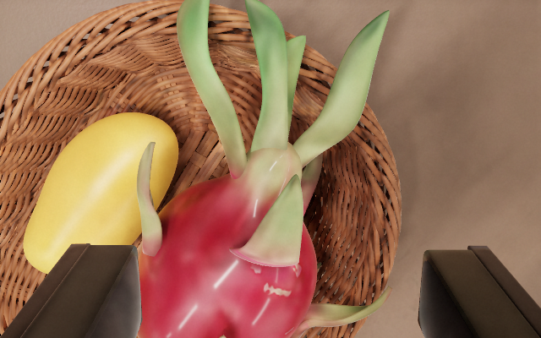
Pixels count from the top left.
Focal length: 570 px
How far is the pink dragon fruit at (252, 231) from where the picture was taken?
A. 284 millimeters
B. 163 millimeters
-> A.
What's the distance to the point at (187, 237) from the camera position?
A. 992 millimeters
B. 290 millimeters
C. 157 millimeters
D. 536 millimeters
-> B.
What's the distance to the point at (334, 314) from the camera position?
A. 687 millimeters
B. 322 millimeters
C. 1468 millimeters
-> B.
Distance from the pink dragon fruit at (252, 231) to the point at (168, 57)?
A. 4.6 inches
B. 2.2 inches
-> A.
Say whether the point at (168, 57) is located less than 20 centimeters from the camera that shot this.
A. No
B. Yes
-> A.
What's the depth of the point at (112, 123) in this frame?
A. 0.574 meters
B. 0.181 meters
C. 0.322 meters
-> C.
